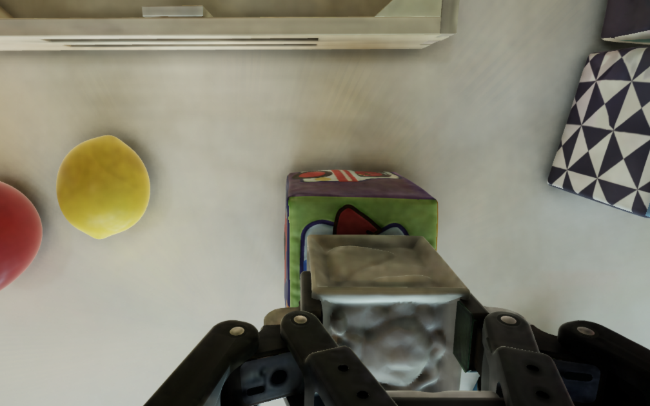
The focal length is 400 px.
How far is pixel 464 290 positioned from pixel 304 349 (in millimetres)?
64

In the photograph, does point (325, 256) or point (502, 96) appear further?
point (502, 96)

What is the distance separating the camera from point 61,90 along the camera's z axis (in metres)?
0.247

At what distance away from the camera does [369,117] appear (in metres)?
0.267

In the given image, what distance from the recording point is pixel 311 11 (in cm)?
24.3

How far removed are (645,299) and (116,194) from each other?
37.5 cm

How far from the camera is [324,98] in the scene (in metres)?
0.262

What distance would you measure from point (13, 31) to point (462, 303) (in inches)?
9.48

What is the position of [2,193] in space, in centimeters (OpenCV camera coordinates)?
(-19.7, -0.6, 22.7)

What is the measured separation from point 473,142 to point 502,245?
0.079m

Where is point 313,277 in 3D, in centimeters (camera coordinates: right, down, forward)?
(-0.4, 2.7, 14.4)

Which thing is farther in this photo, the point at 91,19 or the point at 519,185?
the point at 519,185

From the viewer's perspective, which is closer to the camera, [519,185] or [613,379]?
[613,379]

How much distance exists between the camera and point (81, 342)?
291 mm

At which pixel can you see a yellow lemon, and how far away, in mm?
(87, 195), 212 mm

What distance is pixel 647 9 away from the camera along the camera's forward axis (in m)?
0.225

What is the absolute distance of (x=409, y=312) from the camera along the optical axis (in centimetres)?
14.5

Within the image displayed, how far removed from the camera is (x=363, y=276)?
154 millimetres
